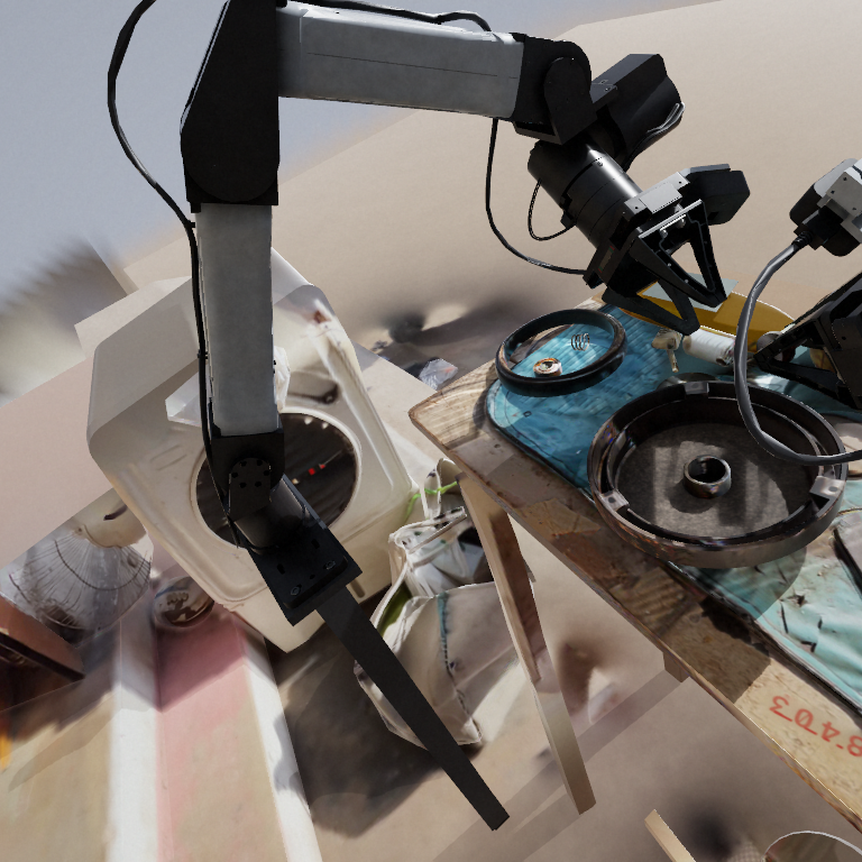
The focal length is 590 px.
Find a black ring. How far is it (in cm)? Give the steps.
Position in the image: (561, 383)
Endpoints: (497, 374), (624, 332)
Span in pixels = sqrt((624 - 497)^2 + (374 - 332)^2) = 134 px
True span: about 15.6 cm
Depth = focal length * true span / span in pixels = 590 * 15.6 / 134 = 68.7 cm
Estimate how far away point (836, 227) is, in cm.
32.6
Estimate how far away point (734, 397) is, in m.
0.53
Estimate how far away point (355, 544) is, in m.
1.50
